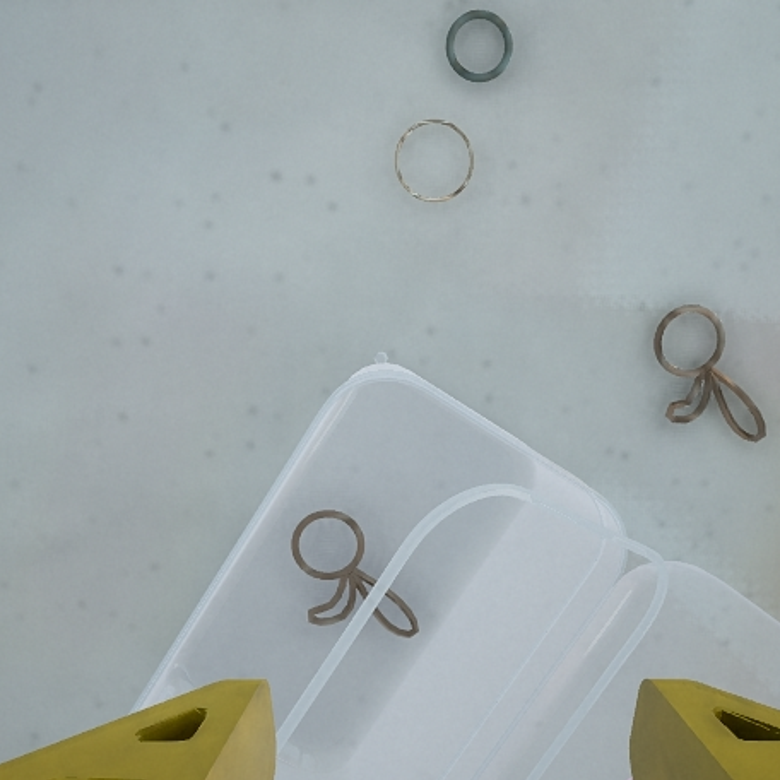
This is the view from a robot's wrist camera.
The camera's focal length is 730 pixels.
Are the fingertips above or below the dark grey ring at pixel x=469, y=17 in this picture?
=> below
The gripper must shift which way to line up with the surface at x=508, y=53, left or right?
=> right
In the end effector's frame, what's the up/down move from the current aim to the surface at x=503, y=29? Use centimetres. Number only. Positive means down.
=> -7
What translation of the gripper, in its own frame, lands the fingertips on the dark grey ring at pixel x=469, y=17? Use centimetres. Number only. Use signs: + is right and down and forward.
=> 1, -8, 15
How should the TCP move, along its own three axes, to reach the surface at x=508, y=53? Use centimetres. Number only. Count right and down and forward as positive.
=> 2, -7, 14
